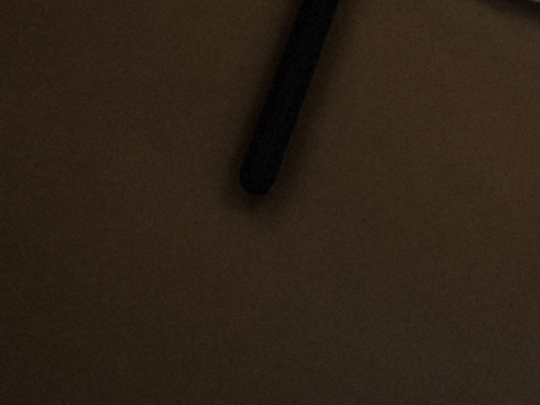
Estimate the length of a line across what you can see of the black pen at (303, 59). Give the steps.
Physical span ≈ 1.1 cm
Edges: (282, 52), (318, 65)
Span in the image = √((318 - 282)² + (65 - 52)²) = 38 px
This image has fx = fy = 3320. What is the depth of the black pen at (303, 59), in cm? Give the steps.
Depth = focal length · physical span / span in the image = 3320 · 1.1 / 38 = 96.1 cm
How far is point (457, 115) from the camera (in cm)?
96.5
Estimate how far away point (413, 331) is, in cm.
93.2
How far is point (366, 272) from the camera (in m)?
0.940
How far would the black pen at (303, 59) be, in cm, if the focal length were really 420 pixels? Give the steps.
Depth = focal length · physical span / span in the image = 420 · 1.1 / 38 = 12.2 cm
